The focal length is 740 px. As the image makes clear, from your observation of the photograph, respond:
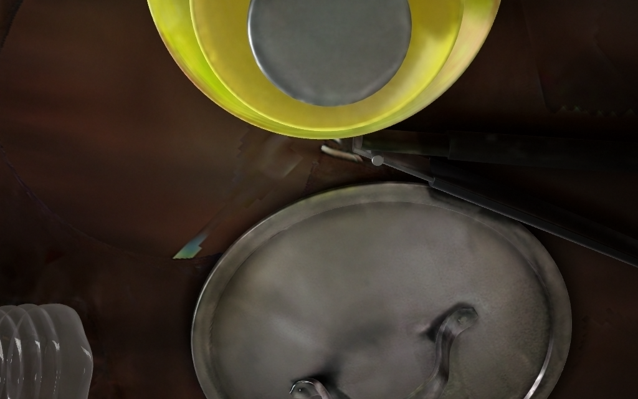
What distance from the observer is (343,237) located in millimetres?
346

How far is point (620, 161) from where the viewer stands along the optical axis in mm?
305

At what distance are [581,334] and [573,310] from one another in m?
0.017

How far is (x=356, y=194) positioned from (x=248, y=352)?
4.18 inches

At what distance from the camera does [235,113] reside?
26.6 centimetres

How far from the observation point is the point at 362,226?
1.128 feet

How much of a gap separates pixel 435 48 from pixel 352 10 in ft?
0.155

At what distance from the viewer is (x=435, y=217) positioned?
13.51 inches

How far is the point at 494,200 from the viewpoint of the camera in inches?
12.54

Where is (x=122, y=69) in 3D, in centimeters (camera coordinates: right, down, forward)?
(-8.2, -5.4, 31.0)

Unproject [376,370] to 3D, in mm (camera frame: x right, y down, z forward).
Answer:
(29, 87, 378)

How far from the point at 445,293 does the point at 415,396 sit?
0.053 meters

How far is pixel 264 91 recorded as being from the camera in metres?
0.233

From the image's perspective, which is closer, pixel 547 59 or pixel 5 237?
pixel 547 59

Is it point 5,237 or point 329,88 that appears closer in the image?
point 329,88

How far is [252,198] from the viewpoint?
0.341 m

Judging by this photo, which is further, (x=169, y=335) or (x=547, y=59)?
(x=169, y=335)
